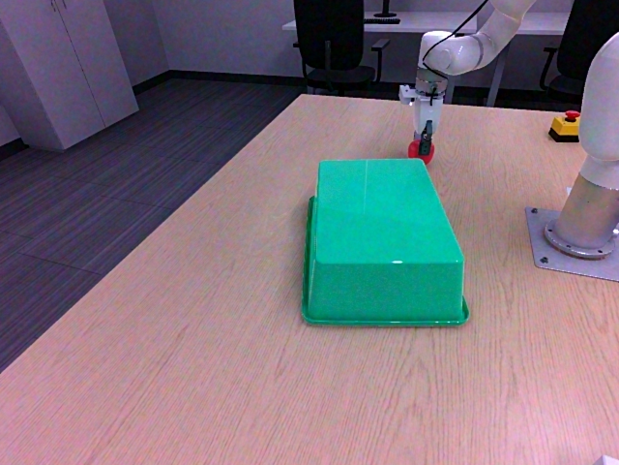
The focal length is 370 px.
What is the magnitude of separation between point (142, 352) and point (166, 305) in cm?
10.2

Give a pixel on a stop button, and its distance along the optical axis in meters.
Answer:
(571, 134), 1.146 meters

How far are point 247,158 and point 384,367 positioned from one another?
2.654 ft

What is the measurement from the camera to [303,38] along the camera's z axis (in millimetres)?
2499

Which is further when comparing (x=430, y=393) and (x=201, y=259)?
(x=201, y=259)

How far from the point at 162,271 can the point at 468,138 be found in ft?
3.36

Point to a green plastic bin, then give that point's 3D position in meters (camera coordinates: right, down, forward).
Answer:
(383,241), at (0.126, 0.016, 0.629)

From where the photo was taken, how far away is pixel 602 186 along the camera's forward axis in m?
0.67

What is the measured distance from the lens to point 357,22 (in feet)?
7.55

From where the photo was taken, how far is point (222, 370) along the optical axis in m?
0.59

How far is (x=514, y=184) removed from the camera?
3.242 feet

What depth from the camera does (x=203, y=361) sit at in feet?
2.00

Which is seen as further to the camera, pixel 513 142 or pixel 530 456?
pixel 513 142

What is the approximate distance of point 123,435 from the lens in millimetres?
522

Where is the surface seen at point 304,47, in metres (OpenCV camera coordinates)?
(-0.037, -1.269, 2.544)

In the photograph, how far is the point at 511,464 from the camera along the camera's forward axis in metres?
0.47

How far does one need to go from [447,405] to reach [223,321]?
1.284 feet

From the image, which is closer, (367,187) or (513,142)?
(367,187)

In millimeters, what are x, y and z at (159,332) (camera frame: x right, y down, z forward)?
(-268, 178, 658)
